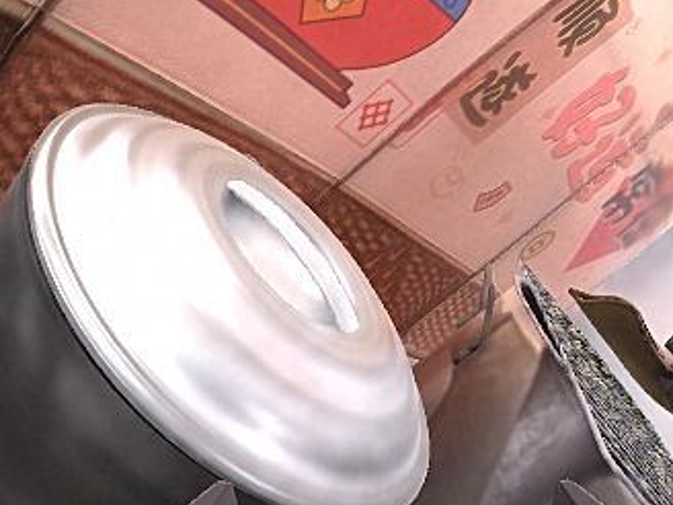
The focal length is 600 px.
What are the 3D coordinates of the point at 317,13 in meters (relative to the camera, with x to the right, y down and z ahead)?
(-0.024, -0.252, 0.597)

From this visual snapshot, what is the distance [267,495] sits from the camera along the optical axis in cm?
23.8

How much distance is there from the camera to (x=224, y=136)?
681 mm

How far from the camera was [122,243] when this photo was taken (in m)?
0.256

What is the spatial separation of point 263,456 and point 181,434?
0.137ft

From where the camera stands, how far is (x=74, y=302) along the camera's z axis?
0.228 m

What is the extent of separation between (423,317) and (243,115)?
74.9cm

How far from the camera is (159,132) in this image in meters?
0.350

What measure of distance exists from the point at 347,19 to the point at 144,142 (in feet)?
1.221

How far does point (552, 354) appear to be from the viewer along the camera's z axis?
1.629 feet

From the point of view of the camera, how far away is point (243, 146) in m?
0.709

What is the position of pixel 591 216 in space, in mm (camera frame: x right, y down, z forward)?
(565, -89, 1245)

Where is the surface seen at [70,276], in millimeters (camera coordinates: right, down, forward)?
(-111, 8, 234)

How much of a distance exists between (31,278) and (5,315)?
29 mm

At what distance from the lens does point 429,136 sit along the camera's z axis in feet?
2.813

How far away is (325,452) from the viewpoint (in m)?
0.271
